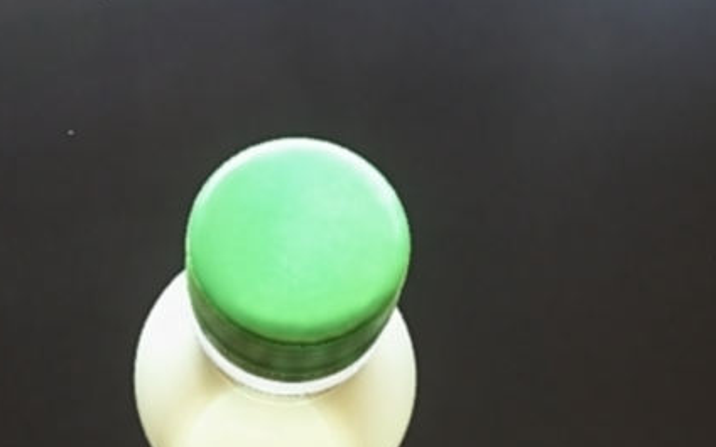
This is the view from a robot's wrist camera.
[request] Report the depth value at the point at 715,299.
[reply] about 12.1 inches
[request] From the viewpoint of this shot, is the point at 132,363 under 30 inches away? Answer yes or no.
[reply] yes
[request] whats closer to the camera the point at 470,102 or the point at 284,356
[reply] the point at 284,356
